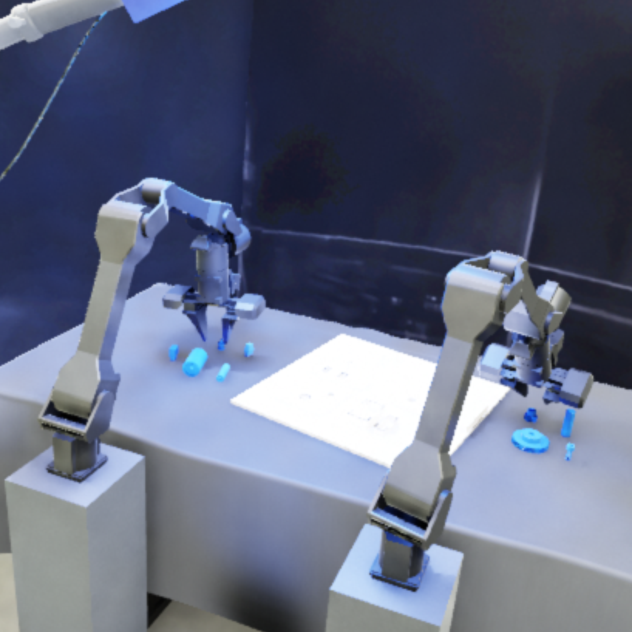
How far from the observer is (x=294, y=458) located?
1.170 m

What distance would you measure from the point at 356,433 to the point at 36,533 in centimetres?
51.0

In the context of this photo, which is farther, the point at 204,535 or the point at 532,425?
the point at 532,425

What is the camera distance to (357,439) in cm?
122.1

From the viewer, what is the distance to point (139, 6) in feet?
3.444

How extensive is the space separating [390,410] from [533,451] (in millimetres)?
256

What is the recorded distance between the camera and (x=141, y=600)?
124.2cm

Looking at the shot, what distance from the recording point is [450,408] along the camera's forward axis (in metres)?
0.899

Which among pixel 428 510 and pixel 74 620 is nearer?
pixel 428 510

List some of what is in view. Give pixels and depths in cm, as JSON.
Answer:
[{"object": "large blue gear", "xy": [532, 442], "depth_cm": 123.9}]

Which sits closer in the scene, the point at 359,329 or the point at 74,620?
the point at 74,620

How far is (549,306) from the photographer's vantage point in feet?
3.601

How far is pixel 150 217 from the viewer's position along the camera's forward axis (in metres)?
1.077

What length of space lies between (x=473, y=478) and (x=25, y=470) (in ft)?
2.214

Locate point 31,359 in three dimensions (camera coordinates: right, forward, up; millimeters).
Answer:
(-537, 1416, -82)

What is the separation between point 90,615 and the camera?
1.105m

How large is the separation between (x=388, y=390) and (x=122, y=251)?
0.572 metres

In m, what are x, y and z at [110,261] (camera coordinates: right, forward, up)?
(-0.298, 1.080, 0.079)
